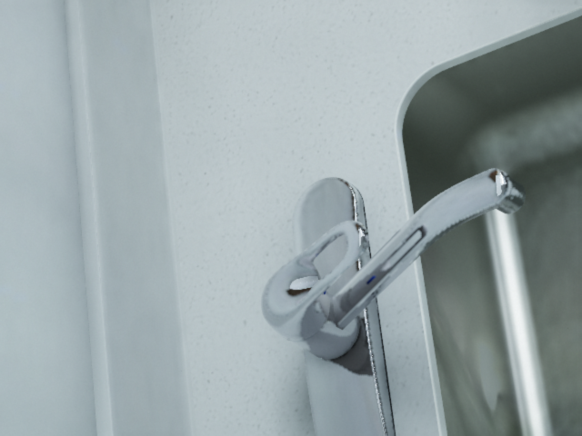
From the lens, the tap spout at pixel (473,201) is about 4.5 feet away.
The actual distance between the tap spout at pixel (473,201) and pixel (60,185) is close to 1.2 feet.
Seen from the camera, the tap lever at pixel (300,288) lies at a depth of 4.8 feet.
The range from the camera to pixel (529,306) is 5.4 feet.
The range from the camera to pixel (433,292) is 5.2 feet.
Seen from the camera, pixel (229,205) lies at a depth of 5.4 feet.
